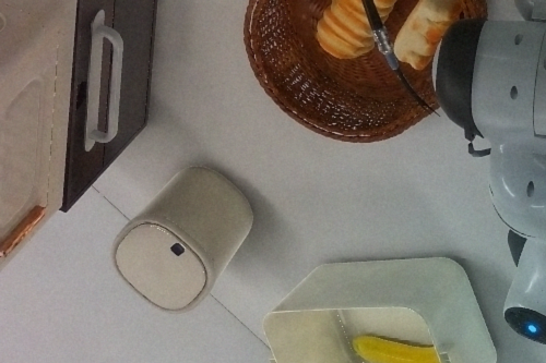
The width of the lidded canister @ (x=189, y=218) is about 0.4 feet.
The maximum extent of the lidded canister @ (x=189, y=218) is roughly 0.6 feet.
